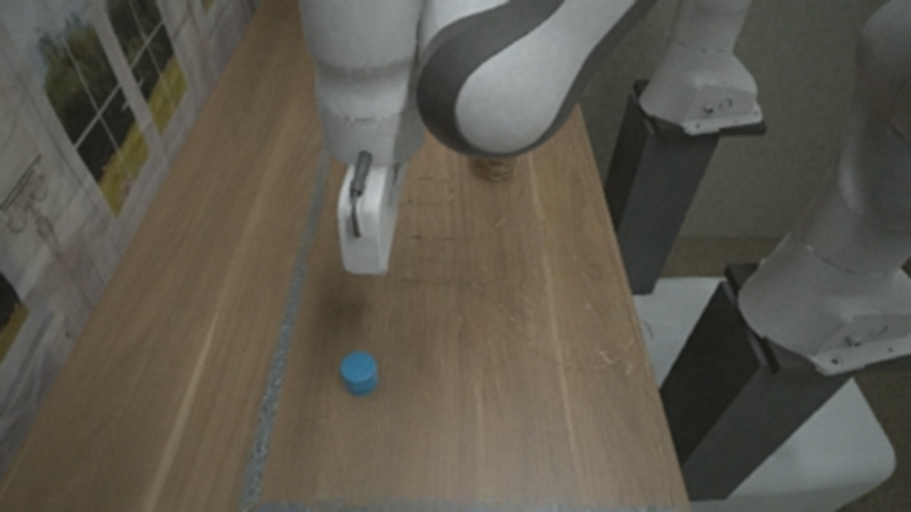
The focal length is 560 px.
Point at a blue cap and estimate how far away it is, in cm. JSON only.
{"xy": [356, 363], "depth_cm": 65.7}
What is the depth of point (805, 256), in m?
0.642
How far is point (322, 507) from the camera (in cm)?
57.9
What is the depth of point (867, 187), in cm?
56.5
